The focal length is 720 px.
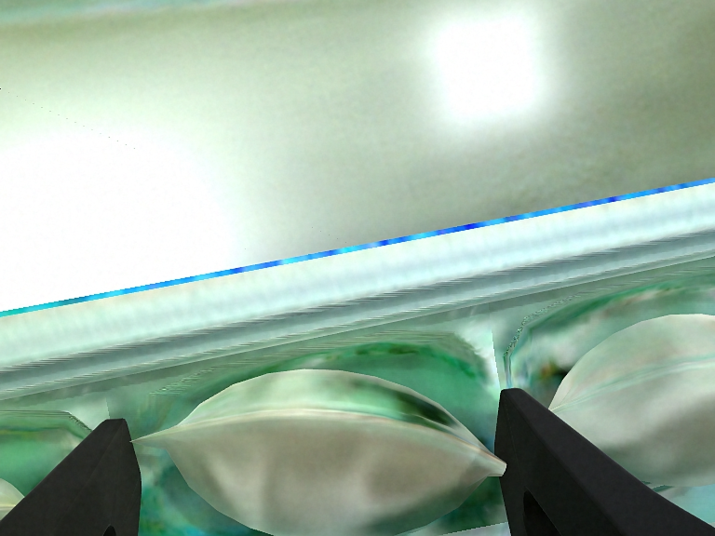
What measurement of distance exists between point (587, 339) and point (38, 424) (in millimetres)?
98

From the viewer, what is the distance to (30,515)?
7.9 centimetres

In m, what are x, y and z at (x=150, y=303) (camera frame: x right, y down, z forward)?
(-0.028, 0.005, 0.097)

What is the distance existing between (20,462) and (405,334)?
0.226 ft

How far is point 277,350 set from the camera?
113 millimetres

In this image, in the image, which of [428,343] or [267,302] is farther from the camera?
[428,343]

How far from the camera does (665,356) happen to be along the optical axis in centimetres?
11.0

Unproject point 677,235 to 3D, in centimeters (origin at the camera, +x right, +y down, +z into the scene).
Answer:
(4.8, -0.5, 10.8)

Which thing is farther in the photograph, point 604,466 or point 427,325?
point 427,325

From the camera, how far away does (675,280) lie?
131 mm

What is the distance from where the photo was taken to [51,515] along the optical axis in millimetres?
78

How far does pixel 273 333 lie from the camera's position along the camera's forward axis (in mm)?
105

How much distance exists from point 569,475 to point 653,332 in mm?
43

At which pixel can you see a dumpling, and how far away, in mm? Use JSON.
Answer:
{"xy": [357, 485], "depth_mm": 107}

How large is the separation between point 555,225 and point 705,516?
0.229ft

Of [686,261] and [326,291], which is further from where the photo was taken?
[686,261]

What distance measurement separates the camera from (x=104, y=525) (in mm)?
92

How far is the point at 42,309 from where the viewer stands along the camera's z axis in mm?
98
